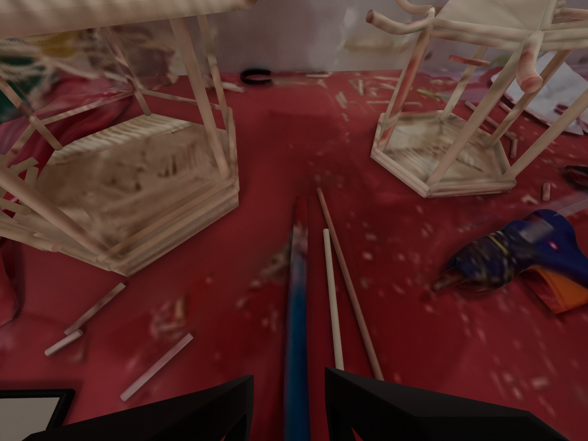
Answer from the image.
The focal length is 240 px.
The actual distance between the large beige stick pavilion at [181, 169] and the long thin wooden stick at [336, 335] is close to 0.198 m.
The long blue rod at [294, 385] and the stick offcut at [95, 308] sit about 0.138 m from each other.
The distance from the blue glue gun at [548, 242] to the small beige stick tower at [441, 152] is 0.123 m.
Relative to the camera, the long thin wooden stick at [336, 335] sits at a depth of 0.150 m.
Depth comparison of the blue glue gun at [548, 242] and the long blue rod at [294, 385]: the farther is the blue glue gun.
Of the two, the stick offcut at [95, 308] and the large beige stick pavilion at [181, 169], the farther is the large beige stick pavilion.
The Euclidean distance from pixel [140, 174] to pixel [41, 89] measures 0.226 m.
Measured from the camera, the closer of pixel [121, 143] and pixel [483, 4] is pixel [483, 4].
